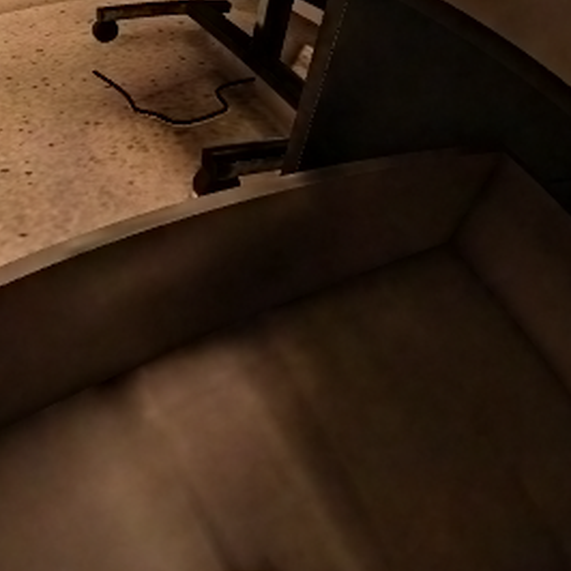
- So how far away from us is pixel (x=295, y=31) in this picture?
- ~1277 mm
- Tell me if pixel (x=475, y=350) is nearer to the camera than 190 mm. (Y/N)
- N
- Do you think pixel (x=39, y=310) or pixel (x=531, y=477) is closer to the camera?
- pixel (x=39, y=310)
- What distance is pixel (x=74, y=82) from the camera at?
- ~871 mm
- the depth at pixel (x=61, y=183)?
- ~655 mm
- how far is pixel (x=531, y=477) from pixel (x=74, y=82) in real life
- ~1001 mm
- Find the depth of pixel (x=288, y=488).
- ~277 mm
